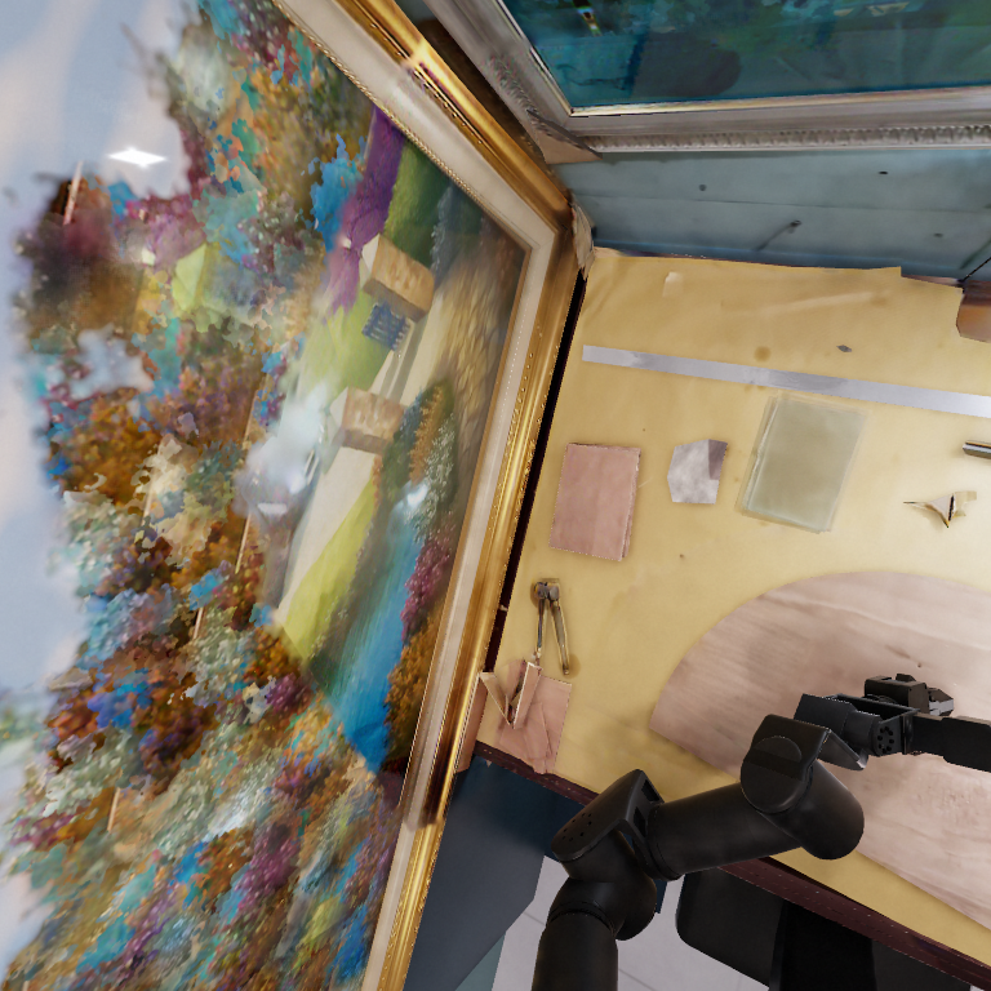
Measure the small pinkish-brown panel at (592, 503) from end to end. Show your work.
Actual size ≈ 17.5 cm
Edges: (584, 553), (603, 447)
Apparent size = √((603 − 584)² + (553 − 447)²) = 108 px
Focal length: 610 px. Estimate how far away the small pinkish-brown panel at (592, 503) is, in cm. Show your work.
Distance from the camera = focal length × actual size ÷ apparent size = 610 × 17.5 ÷ 108 = 98.8 cm
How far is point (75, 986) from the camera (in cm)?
54.7
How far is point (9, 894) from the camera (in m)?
0.48
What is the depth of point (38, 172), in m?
0.41
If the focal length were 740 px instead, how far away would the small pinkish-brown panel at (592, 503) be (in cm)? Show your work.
Distance from the camera = focal length × actual size ÷ apparent size = 740 × 17.5 ÷ 108 = 119.9 cm
